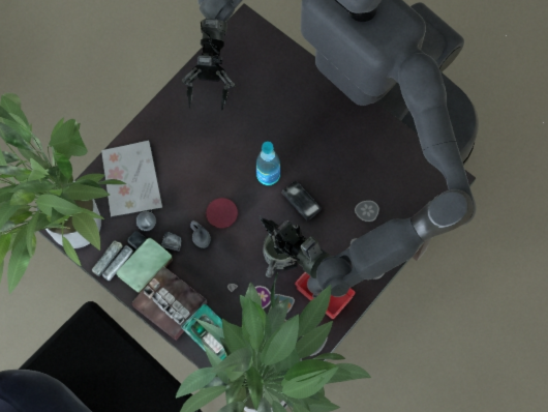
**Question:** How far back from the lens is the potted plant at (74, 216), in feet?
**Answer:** 10.0 ft.

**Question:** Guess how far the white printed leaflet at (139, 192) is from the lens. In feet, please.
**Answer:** 11.0 ft.

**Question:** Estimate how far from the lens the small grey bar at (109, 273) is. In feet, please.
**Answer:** 10.7 ft.

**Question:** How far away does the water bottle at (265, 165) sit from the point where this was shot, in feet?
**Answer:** 10.6 ft.

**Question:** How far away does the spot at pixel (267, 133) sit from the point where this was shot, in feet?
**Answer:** 11.2 ft.

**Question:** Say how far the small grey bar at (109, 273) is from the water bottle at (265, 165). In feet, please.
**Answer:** 1.8 ft.

